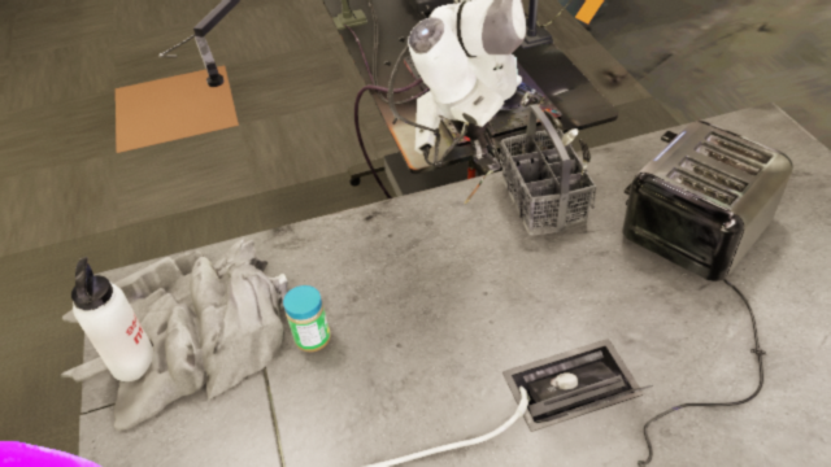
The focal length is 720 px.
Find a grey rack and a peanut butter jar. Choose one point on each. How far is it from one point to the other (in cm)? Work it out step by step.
Grey rack: at (557, 177), depth ≈ 167.3 cm
Peanut butter jar: at (308, 334), depth ≈ 139.6 cm
Gap in the image plane ≈ 63.3 cm
Depth gap = 167.3 − 139.6 = 27.7 cm
Straight-line distance = √(gap in the image plane² + depth gap²) = √(63.3² + 27.7²) = 69.1 cm
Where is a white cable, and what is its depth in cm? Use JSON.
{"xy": [522, 410], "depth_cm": 128.4}
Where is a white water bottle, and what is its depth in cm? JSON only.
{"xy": [122, 328], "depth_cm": 132.7}
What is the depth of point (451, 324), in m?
1.471
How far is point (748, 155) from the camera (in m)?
1.540
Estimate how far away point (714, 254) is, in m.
1.440
